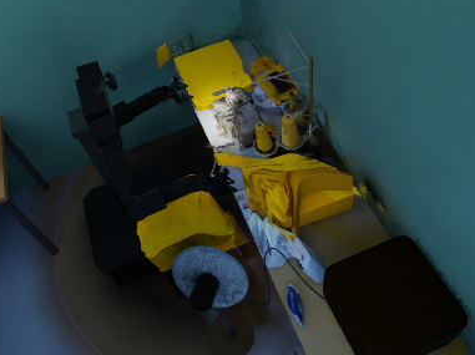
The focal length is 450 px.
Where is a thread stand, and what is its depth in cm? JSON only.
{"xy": [311, 121], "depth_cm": 207.2}
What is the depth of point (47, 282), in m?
2.849
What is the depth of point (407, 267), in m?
1.643
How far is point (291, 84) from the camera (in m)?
2.437
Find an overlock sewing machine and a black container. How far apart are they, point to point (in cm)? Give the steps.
Overlock sewing machine: pixel (242, 96), depth ≈ 232.2 cm
Black container: pixel (399, 319), depth ≈ 153.8 cm
Difference across the image ≈ 98.8 cm
Depth difference = 232.2 − 153.8 = 78.4 cm
Distance = √(difference across the image² + depth difference²) = √(98.8² + 78.4²) = 126.1 cm
